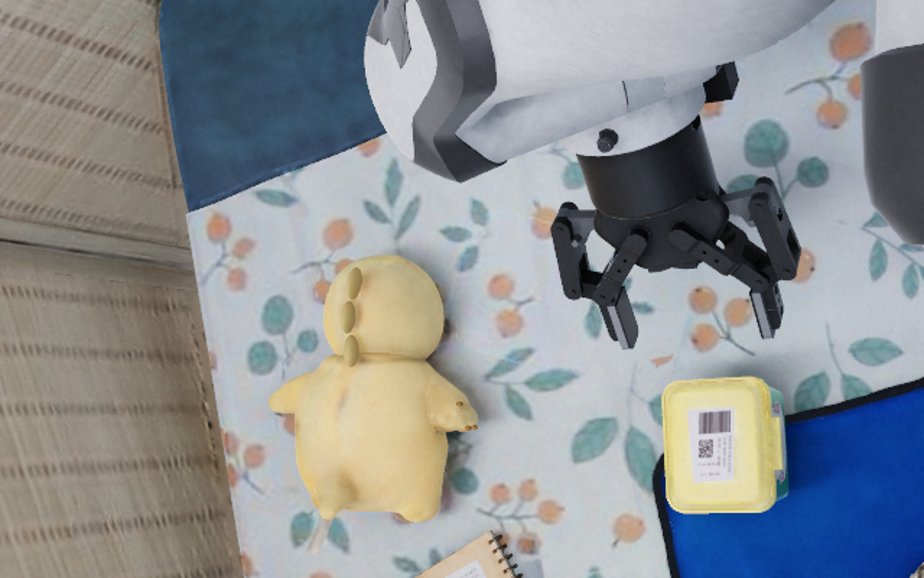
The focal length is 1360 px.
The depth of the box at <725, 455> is 89.0 cm.
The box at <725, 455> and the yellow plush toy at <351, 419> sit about 27.4 cm from each other.
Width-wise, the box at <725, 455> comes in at 8.7 cm.
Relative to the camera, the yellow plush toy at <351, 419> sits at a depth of 99.2 cm.
